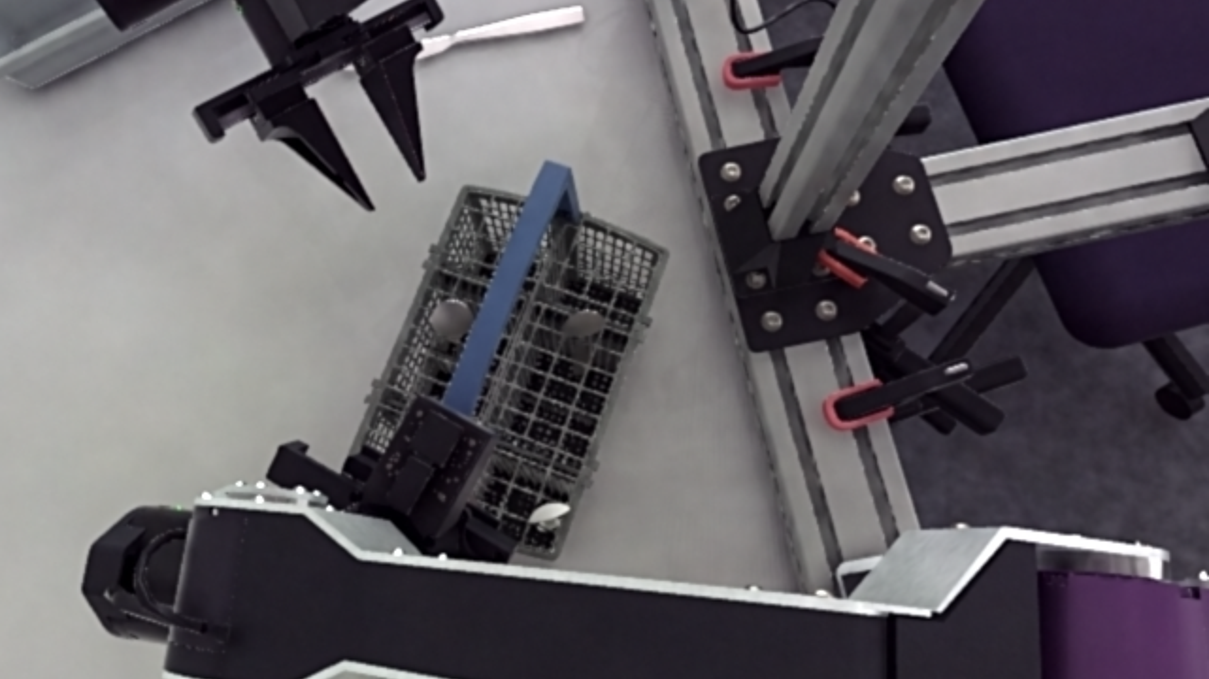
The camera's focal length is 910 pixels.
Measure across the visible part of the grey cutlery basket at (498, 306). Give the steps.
Real size ≈ 14.8 cm
Opposite edges: (412, 303), (619, 392)
Size in pixels = √((619 − 412)² + (392 − 303)²) = 225 px
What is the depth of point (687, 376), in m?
0.692
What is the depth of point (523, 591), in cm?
24.7
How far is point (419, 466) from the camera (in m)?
0.406
